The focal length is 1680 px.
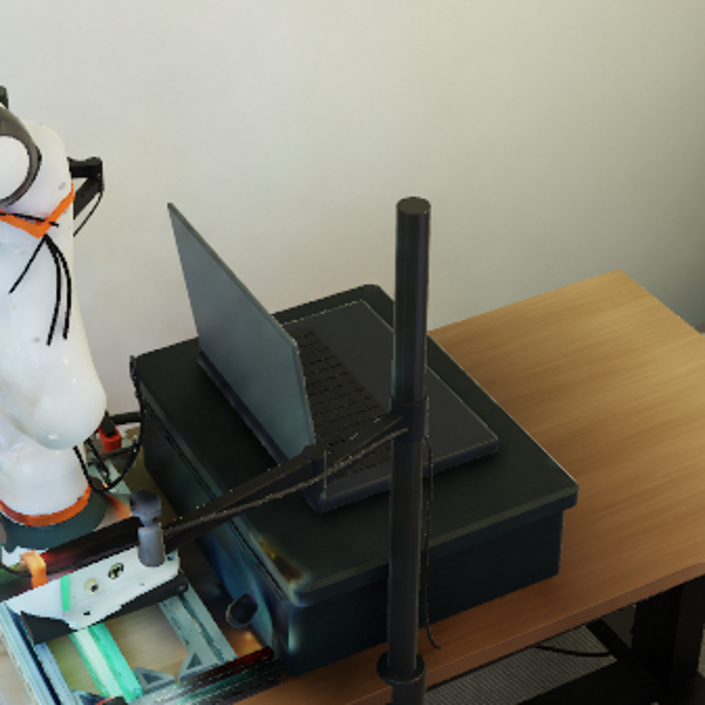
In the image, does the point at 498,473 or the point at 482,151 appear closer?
the point at 498,473

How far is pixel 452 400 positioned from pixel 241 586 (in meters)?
0.36

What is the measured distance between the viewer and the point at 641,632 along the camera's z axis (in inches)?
111.87

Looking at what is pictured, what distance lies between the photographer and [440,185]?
3.02 metres

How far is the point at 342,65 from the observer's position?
2.76 metres

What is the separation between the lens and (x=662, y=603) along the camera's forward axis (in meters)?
2.75

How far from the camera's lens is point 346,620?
79.20 inches

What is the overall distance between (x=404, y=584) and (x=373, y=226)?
114.1cm

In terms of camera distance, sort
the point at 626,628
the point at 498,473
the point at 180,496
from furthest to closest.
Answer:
the point at 626,628
the point at 180,496
the point at 498,473

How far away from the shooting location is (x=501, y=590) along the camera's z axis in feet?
6.99

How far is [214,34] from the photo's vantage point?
258.9 centimetres

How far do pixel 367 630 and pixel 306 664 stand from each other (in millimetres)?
84

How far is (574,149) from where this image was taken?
10.376 ft

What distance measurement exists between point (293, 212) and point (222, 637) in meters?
1.01

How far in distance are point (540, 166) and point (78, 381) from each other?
1.52m

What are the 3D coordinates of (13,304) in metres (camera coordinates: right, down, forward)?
(-0.367, -0.052, 1.799)

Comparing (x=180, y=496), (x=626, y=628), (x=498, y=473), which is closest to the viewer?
(x=498, y=473)

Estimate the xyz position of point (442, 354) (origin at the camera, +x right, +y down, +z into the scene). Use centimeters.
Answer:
(12.0, 0.2, 227.3)

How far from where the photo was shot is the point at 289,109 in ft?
9.01

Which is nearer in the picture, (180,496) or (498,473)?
(498,473)

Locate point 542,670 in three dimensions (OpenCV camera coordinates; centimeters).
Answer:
(33.8, 56.7, 305.9)

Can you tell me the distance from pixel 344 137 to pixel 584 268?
0.72 meters
